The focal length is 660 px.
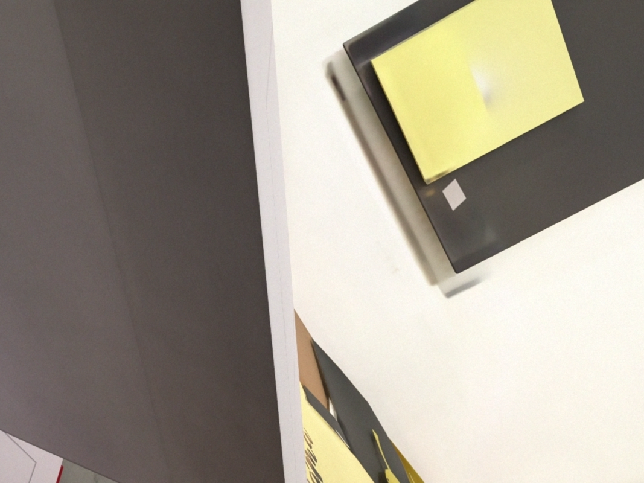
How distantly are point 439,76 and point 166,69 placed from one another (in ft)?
2.616

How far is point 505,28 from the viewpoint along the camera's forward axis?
0.872 metres

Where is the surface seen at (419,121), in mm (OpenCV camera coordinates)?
(133, -164, 906)

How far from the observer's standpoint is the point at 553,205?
998 mm

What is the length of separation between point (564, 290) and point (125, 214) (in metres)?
1.044

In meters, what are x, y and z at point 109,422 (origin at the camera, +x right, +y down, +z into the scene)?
(-0.078, 0.067, 0.242)

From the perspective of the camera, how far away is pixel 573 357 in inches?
45.80

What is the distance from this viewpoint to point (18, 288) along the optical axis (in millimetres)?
223

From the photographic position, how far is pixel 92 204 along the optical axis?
0.182m

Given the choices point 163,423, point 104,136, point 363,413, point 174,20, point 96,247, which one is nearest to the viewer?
point 174,20

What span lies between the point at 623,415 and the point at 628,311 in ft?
0.713

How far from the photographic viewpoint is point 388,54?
2.845 feet

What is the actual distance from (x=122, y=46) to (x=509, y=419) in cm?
118.2

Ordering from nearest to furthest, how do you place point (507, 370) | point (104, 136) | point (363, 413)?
point (104, 136)
point (363, 413)
point (507, 370)

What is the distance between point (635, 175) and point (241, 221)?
0.987 metres

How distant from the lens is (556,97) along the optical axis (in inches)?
36.03

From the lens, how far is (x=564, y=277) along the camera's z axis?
110.0 cm

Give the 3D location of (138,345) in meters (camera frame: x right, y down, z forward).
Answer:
(-0.058, 0.033, 0.207)

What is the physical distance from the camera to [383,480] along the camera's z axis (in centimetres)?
93.3

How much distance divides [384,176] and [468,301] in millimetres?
264

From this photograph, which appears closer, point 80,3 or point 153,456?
point 80,3

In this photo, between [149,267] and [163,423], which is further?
[163,423]

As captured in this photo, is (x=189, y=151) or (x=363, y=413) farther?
(x=363, y=413)
